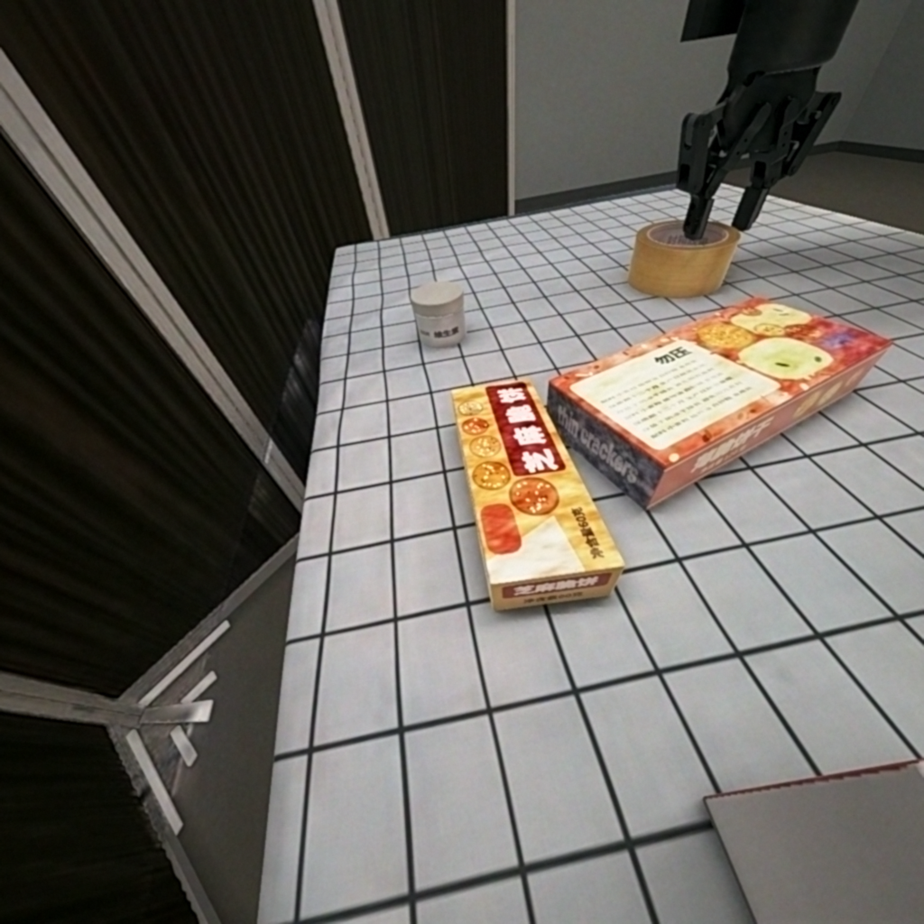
**How wide is the yellow snack box @ column 526, row 476, for grasping purposes?
A) 4 cm
B) 6 cm**
B) 6 cm

**How wide is the orange snack box @ column 725, row 380, for grasping purposes?
A) 10 cm
B) 16 cm
C) 7 cm**
A) 10 cm

**How far from the camera would you say the yellow snack box @ column 526, row 476 is?
A) 20 cm
B) 8 cm
C) 6 cm
D) 13 cm**
A) 20 cm

